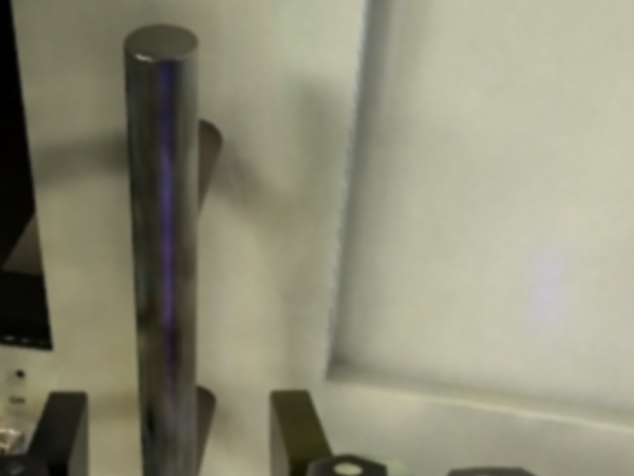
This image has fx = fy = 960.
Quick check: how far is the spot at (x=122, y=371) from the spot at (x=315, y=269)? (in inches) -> 2.4
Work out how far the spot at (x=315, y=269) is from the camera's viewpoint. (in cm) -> 20.7
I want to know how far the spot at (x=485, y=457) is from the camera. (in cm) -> 23.8
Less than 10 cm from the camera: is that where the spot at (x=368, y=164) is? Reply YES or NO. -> NO.
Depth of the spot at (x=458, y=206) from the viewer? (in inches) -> 7.9
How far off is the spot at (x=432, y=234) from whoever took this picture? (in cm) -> 20.5
